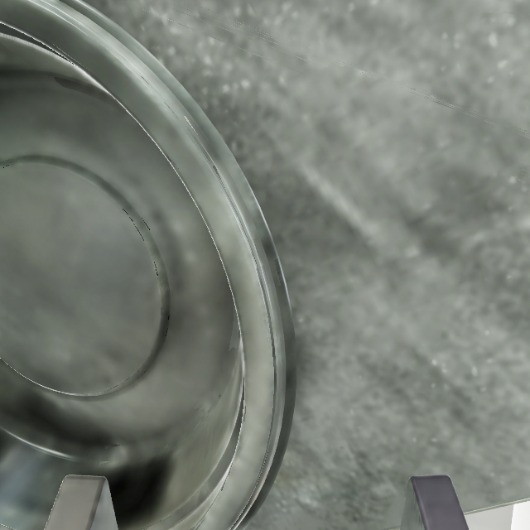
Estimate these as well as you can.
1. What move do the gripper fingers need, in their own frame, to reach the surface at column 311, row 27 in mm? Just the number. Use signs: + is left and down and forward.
(-12, -72, 82)
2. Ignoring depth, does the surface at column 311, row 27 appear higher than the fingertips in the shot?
yes
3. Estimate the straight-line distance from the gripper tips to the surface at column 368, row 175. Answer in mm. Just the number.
84
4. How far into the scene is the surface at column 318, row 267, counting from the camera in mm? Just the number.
165
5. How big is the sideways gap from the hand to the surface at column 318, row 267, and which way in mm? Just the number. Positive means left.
-16
